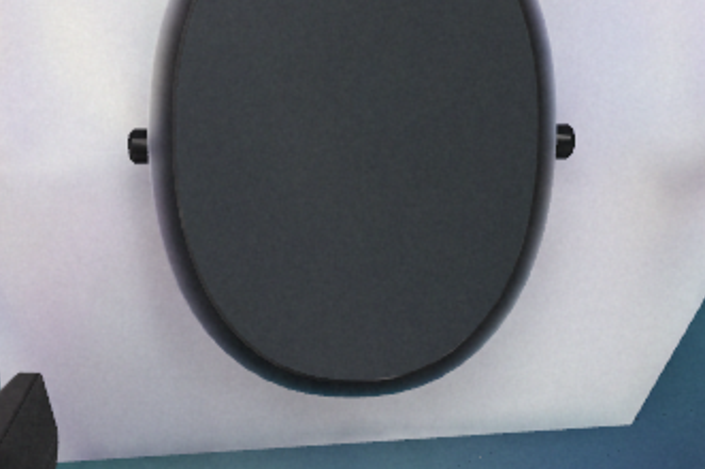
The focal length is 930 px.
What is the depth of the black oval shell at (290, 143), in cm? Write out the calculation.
Physical span ≈ 8.2 cm
Edges: (127, 143), (574, 143)
Span in pixels = 574 - 127 = 447 px
Distance = focal length · physical span / span in pixels = 930 · 8.2 / 447 = 17.1 cm
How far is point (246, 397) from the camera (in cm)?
18.9
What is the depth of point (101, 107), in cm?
17.9
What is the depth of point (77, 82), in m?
0.178
